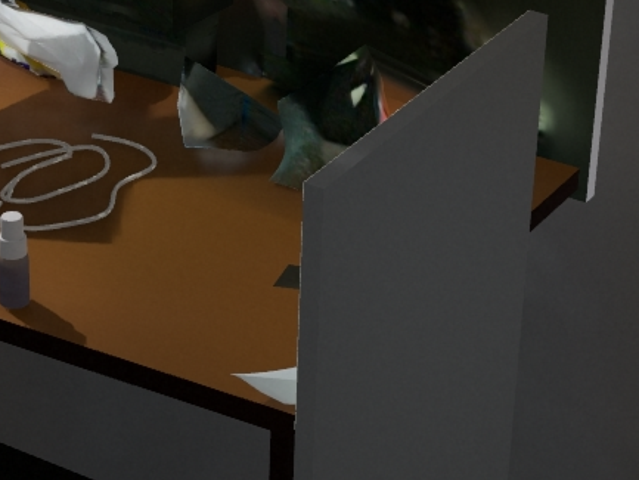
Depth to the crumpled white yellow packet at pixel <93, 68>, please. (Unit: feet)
8.8
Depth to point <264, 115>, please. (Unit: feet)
8.8
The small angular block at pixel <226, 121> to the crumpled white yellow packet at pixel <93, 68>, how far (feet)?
0.5
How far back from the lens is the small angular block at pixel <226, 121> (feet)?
8.7
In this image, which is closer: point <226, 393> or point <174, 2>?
point <226, 393>
